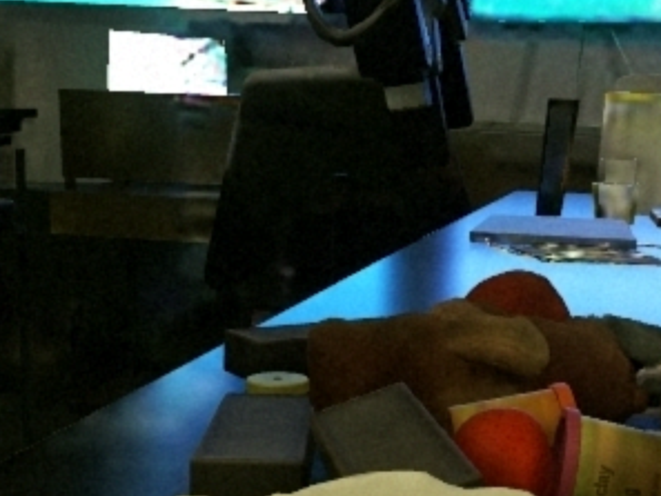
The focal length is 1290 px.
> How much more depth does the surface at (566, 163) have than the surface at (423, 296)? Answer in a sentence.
The camera's distance to the surface at (566, 163) is greater than its distance to the surface at (423, 296) by 0.82 meters.
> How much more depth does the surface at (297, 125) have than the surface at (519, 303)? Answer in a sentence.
The camera's distance to the surface at (297, 125) is greater than its distance to the surface at (519, 303) by 1.55 meters.
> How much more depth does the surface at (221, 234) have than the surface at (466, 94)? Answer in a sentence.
The camera's distance to the surface at (221, 234) is greater than its distance to the surface at (466, 94) by 1.82 meters.
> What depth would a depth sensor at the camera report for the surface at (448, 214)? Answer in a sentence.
The surface at (448, 214) has a depth from the camera of 2.30 meters.
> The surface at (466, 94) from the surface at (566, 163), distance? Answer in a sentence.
The surface at (466, 94) and the surface at (566, 163) sit about 1.47 meters from each other.
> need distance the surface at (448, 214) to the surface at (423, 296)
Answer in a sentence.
The straight-line distance between the surface at (448, 214) and the surface at (423, 296) is 1.11 meters.
